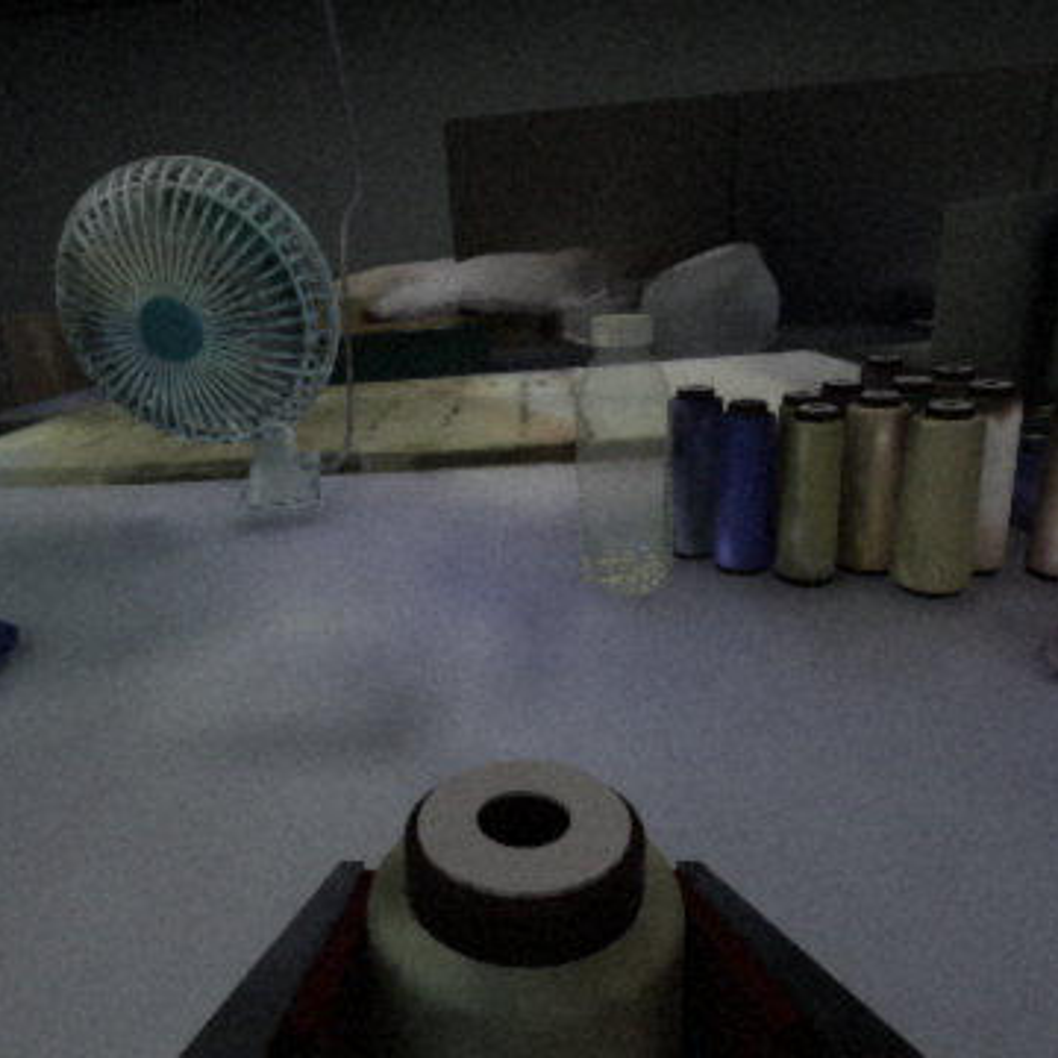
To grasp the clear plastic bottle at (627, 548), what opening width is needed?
about 63 mm
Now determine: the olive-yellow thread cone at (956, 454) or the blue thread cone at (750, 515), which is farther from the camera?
the blue thread cone
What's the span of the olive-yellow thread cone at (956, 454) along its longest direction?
about 127 mm
